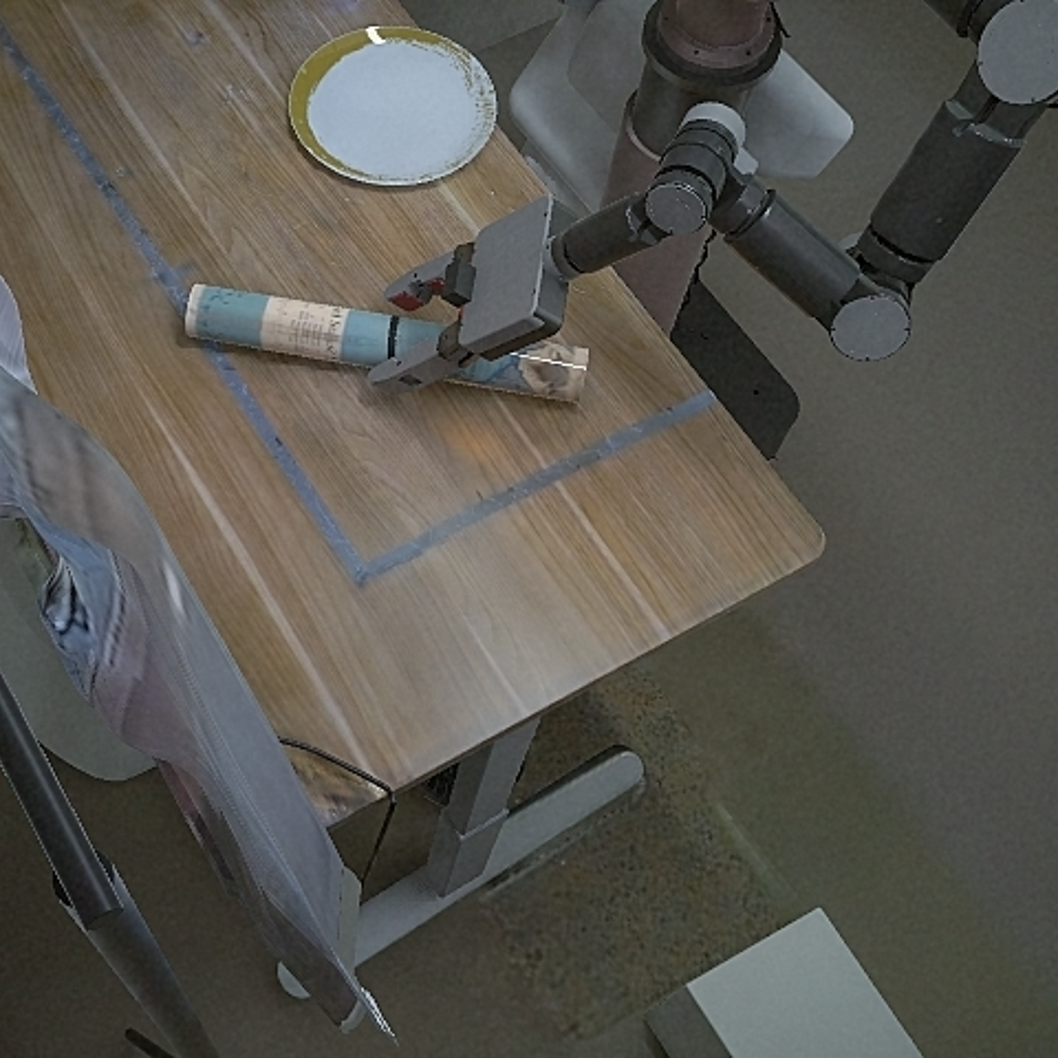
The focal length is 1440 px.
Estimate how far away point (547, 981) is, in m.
2.194
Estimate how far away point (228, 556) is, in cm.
155.2
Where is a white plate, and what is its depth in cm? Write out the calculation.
Position in the image: (353, 89)
Opposite edges: (288, 105), (495, 105)
Apparent span = 495 − 288 = 207 px
Actual span ≈ 26.0 cm
Distance = focal length × actual span ÷ apparent span = 1440 × 26.0 ÷ 207 = 180.9 cm
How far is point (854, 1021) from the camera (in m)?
1.895
